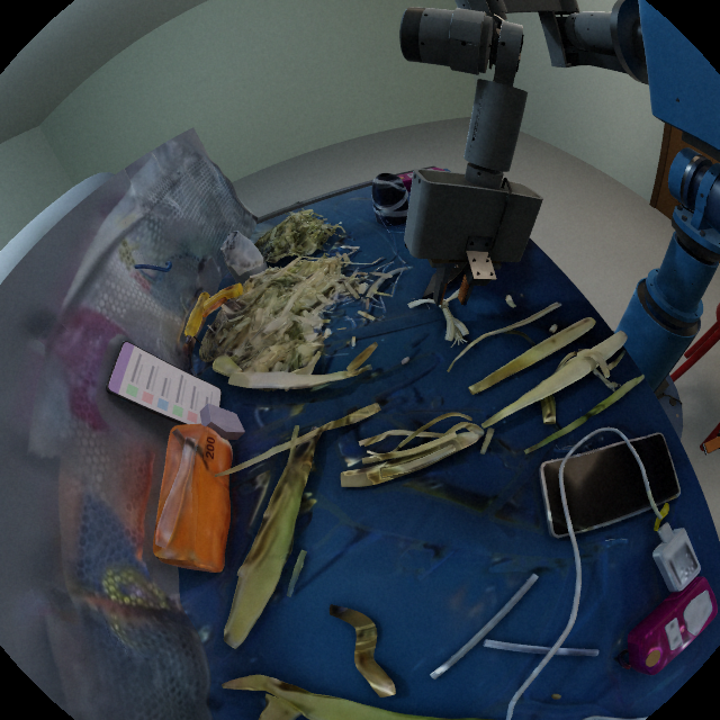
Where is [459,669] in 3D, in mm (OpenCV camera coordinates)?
(88, 275, 174)

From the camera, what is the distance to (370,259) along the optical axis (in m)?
0.54

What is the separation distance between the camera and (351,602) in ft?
0.78

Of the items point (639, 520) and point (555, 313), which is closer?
point (639, 520)

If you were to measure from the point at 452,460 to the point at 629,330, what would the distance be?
487 millimetres

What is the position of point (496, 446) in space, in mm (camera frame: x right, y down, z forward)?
(141, 89, 298)

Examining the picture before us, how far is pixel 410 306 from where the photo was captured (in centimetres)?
44.3

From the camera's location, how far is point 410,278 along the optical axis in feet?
1.58

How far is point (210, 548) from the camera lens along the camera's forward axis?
257 mm

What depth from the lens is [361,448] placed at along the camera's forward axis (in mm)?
336

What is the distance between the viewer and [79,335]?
0.850ft

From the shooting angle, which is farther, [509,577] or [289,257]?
[289,257]

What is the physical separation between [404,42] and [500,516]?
436 millimetres

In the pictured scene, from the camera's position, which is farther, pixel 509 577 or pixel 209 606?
pixel 209 606

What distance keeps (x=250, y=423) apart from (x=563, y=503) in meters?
0.37

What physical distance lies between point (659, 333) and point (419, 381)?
1.536 feet

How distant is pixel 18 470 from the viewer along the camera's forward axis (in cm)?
14.4
